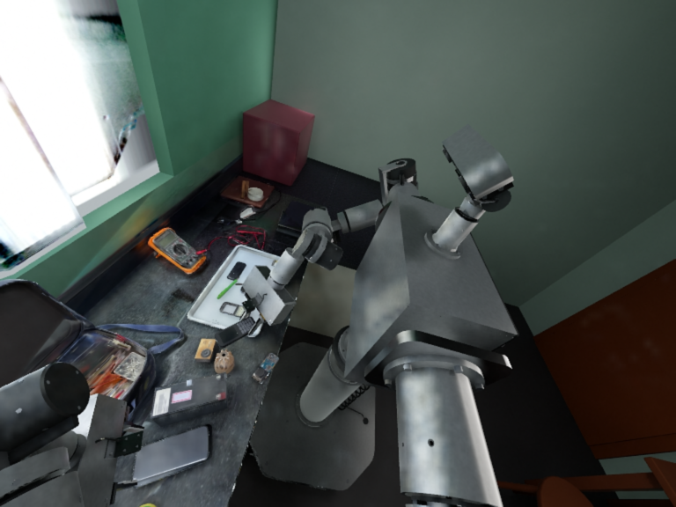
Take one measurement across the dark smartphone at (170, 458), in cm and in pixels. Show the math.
Real span ≈ 7.8 cm
Opposite edges: (163, 439), (176, 472)
Span in the image = √((176 - 163)² + (472 - 439)²) = 35 px
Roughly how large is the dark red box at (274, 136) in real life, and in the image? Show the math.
Real span ≈ 52.5 cm
Opposite edges: (262, 176), (285, 103)
Span in the image = √((285 - 262)² + (176 - 103)²) = 77 px
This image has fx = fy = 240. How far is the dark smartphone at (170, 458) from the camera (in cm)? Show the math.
Depth = focal length · real span / span in the image = 240 · 7.8 / 35 = 53.5 cm
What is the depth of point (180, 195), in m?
1.010
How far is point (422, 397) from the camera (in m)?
0.292
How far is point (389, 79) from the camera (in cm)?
151.7
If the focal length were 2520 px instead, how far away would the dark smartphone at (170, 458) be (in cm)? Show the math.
Depth = focal length · real span / span in the image = 2520 · 7.8 / 35 = 561.6 cm
